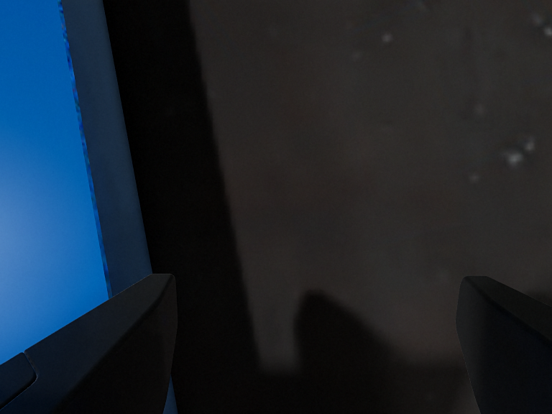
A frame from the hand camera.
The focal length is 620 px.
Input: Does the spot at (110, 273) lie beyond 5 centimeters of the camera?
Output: yes
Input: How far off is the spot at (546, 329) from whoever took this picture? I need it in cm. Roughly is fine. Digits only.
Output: 8
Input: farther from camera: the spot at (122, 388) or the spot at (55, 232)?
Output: spot at (55, 232)
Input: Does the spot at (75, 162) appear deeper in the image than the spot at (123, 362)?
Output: yes
